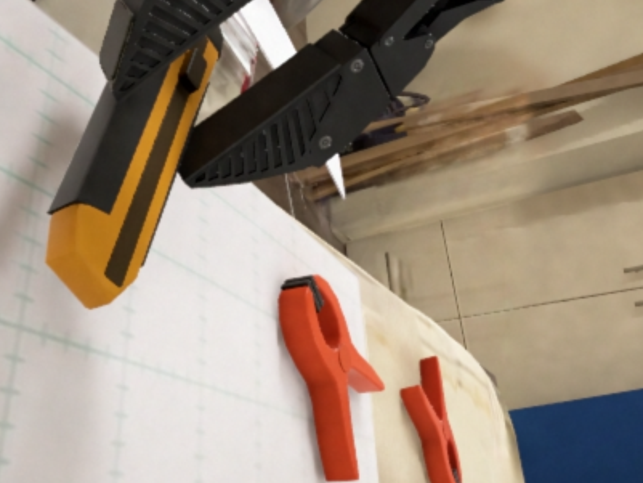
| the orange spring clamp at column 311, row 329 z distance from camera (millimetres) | 342 |
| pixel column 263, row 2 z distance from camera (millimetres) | 1021 |
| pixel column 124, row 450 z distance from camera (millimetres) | 217 |
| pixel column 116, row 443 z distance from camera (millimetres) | 214 |
